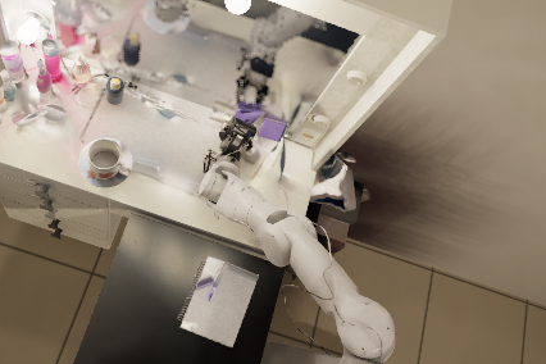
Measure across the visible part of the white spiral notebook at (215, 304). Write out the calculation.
True size ≈ 20.8 cm
Edges: (203, 336), (232, 264)
Size in pixels = √((232 − 203)² + (336 − 264)²) = 78 px
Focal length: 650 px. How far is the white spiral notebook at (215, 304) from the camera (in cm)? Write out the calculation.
Distance from the camera = focal length × true size / size in pixels = 650 × 20.8 / 78 = 173.3 cm
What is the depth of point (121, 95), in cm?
188.3
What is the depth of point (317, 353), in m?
2.240
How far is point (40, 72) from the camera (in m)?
1.777
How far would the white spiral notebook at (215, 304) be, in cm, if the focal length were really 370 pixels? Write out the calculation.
Distance from the camera = focal length × true size / size in pixels = 370 × 20.8 / 78 = 98.7 cm
